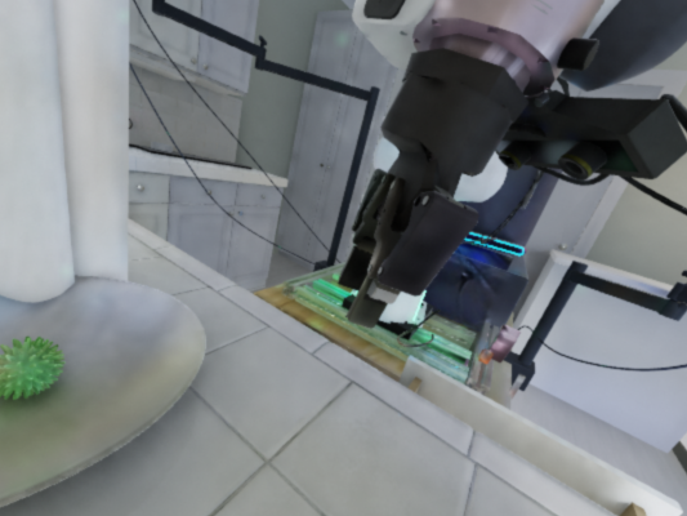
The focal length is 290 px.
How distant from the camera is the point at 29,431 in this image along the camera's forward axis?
0.493 ft

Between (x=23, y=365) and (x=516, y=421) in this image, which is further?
(x=516, y=421)

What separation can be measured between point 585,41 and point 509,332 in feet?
1.675

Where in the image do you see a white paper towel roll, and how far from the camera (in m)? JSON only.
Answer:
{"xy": [32, 94], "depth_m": 0.200}

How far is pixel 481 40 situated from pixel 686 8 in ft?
0.501

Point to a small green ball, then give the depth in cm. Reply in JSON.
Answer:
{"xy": [40, 360], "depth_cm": 16.7}

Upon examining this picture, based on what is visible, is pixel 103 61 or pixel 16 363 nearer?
pixel 16 363

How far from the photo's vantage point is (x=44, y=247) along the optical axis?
226 millimetres

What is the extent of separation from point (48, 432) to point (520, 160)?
35.9cm

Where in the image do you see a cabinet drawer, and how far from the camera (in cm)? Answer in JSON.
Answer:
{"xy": [155, 187], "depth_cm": 145.7}

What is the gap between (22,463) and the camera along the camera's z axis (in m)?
0.128

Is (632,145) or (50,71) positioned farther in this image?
(50,71)

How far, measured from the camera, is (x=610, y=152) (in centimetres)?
17.6

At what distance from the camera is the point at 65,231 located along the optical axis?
0.782 feet

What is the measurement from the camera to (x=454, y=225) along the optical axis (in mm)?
154

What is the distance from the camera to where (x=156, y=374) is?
199mm

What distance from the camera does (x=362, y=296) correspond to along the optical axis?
0.203 metres

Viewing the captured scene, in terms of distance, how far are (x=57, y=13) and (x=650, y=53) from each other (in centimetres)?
41.4

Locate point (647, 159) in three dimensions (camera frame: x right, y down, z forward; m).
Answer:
(0.153, -0.048, 0.164)

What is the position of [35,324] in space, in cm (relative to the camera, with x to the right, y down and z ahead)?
(-25.2, 5.6, 22.0)
